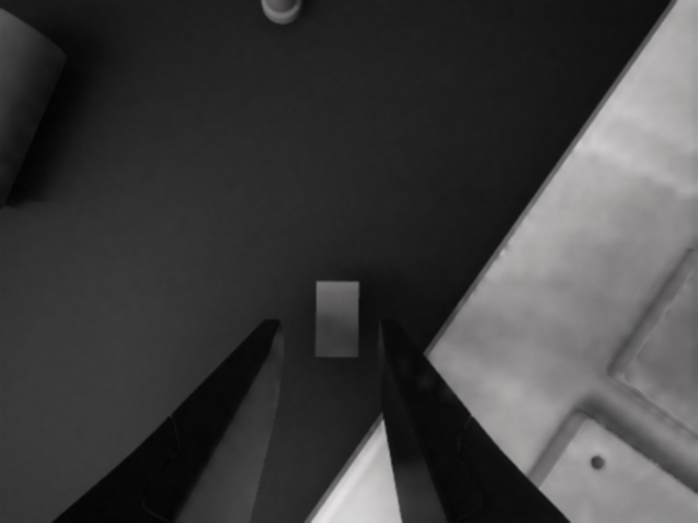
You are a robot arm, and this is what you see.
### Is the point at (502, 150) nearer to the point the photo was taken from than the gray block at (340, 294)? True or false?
False

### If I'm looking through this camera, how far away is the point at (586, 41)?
13.5 cm

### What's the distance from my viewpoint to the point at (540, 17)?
13.5 cm

